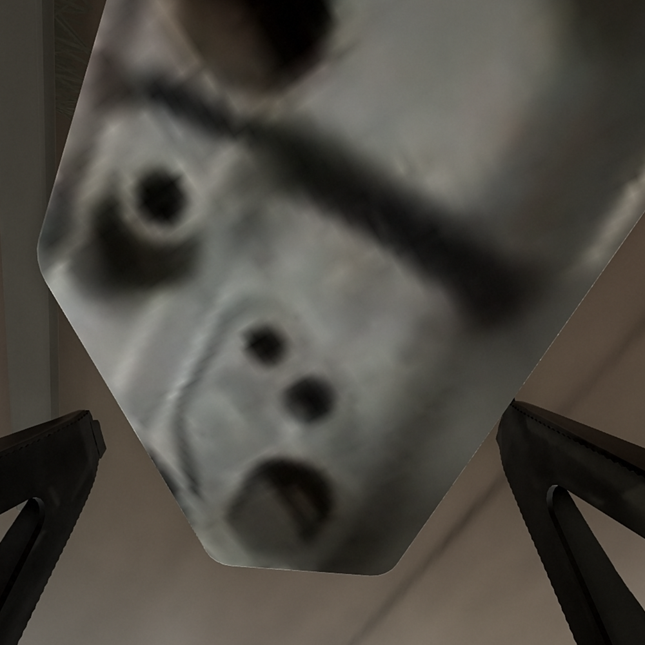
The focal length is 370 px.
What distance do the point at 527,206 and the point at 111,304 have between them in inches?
2.86

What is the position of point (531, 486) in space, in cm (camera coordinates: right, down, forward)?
(4.2, 3.3, 7.5)

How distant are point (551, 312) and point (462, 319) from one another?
0.050ft

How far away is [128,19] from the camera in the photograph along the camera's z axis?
54 mm

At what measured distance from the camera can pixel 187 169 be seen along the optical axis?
0.195 ft

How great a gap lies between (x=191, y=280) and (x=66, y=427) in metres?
0.041

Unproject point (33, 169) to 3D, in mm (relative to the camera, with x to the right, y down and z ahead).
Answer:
(-61, -32, 78)

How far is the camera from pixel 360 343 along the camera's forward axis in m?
0.068

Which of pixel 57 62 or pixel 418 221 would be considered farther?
pixel 57 62

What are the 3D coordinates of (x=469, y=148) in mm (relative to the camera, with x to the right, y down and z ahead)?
(23, -27, 58)

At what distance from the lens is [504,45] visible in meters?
0.054

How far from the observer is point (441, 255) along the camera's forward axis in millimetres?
63

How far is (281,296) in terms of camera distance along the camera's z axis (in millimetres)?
65

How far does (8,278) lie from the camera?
8.5cm

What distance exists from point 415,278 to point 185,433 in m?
0.053

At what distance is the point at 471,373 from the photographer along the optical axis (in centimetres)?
6.9

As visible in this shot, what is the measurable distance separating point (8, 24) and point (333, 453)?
104 mm

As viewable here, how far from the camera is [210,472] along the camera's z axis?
7.6cm

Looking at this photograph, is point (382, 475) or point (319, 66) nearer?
point (319, 66)
